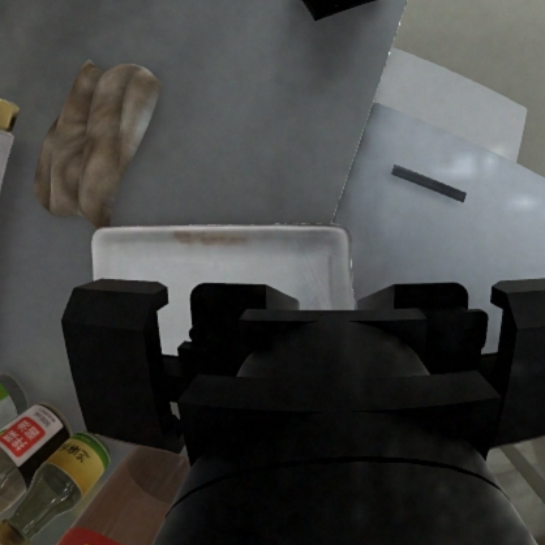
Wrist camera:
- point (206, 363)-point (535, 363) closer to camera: point (535, 363)
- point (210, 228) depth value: 247 mm
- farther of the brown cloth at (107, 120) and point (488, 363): the brown cloth at (107, 120)
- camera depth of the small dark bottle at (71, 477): 249 mm
